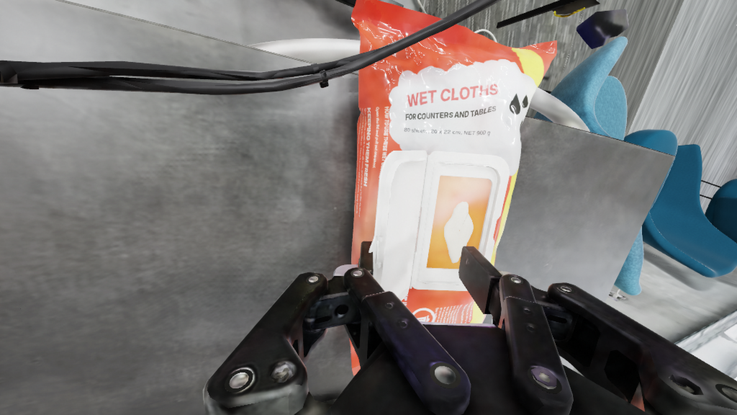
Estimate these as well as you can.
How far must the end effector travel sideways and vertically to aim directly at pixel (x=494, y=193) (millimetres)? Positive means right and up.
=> (64, 31)
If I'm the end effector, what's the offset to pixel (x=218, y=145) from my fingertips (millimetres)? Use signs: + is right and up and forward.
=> (-126, 66, 22)
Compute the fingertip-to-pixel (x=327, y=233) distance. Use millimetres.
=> 86
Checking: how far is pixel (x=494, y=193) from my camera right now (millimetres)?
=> 196
